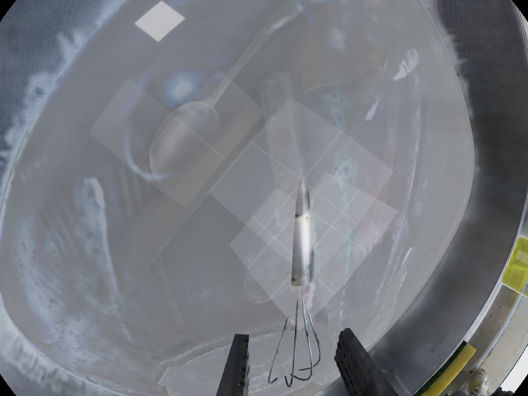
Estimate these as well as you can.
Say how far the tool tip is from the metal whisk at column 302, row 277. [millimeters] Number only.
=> 41
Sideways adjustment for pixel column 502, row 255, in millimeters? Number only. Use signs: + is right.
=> 250
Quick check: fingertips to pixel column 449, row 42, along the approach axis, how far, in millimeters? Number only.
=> 19
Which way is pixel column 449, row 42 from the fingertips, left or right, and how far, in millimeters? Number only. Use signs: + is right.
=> 145
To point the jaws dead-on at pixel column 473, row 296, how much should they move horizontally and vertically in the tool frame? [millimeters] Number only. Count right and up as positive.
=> 209, -28
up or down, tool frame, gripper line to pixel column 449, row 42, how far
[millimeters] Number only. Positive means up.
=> 213
